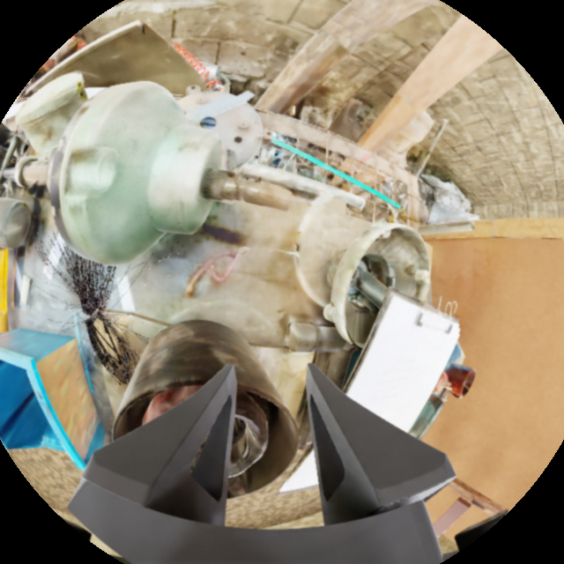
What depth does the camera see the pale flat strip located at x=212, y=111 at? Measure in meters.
The camera is 0.226 meters from the pale flat strip located at x=212, y=111.
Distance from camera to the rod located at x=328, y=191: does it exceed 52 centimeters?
no
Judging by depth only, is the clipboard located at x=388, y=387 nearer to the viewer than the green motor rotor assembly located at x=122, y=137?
no
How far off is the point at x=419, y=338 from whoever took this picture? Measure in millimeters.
The depth is 232 millimeters.
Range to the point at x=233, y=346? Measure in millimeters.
Roughly 191 millimeters from the viewpoint.
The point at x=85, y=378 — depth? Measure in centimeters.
That's 19.6 centimeters.
